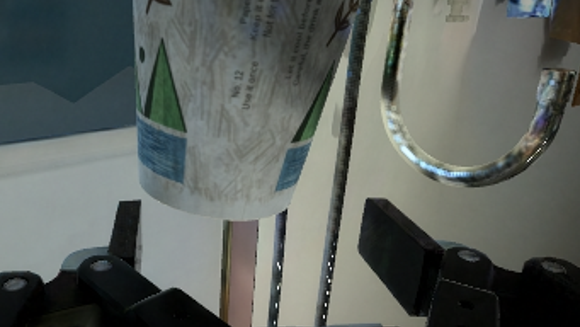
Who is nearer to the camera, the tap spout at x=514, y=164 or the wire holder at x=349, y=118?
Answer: the wire holder
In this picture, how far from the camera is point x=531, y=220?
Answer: 1.780 m
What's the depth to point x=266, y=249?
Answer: 0.759 m
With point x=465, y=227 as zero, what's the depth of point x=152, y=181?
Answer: -1.201 m
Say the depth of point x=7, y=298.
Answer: 0.088 m
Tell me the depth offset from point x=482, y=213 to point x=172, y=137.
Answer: -1.276 m
